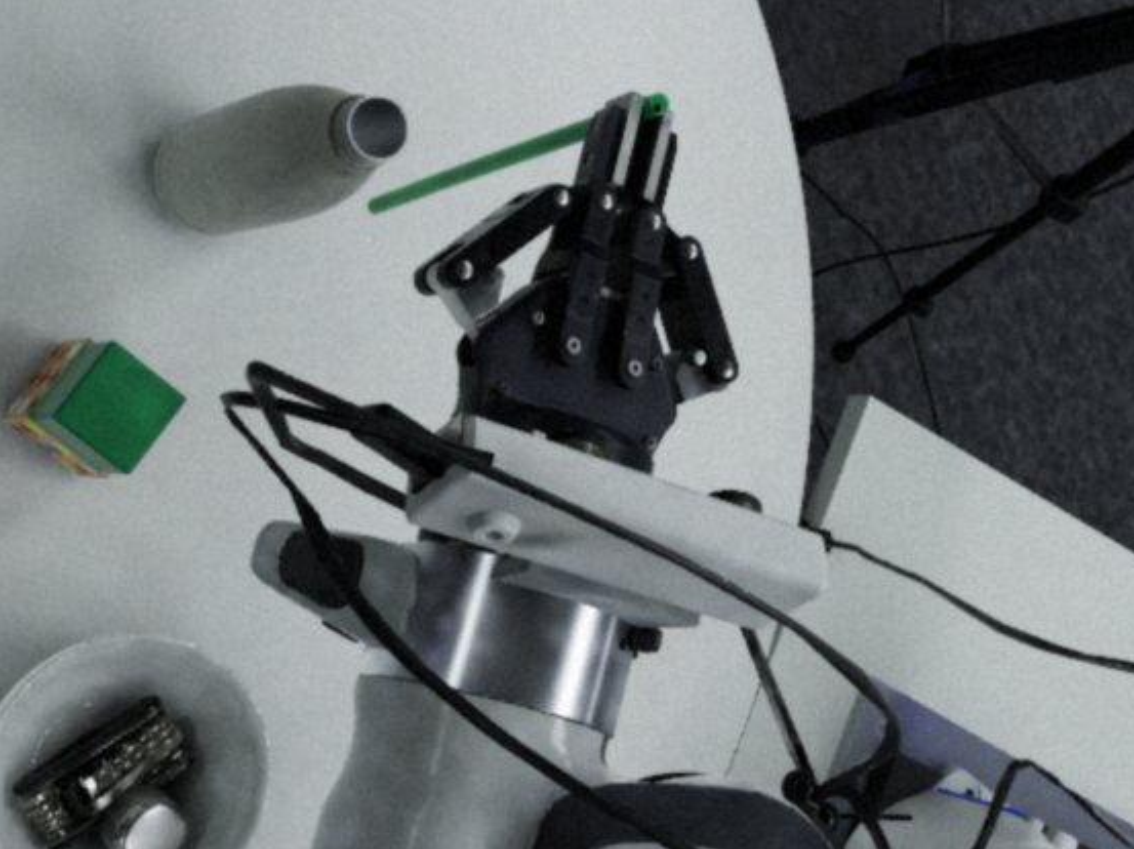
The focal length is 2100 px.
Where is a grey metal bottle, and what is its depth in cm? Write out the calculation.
Pixel: (228, 156)
Opposite edges: (261, 92), (303, 219)
Size in pixels = √((303 - 261)² + (219 - 92)²) = 134 px
Actual size ≈ 6.8 cm
Distance from the camera = focal length × actual size / size in pixels = 2100 × 6.8 / 134 = 106.6 cm
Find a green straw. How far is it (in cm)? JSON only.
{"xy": [497, 163], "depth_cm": 86.4}
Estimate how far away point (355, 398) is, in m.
1.247
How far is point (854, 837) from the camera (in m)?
1.392
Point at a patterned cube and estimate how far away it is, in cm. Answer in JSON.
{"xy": [42, 437], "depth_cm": 111.5}
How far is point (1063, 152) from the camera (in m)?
2.556
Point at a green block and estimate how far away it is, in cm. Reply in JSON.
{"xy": [89, 398], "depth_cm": 105.8}
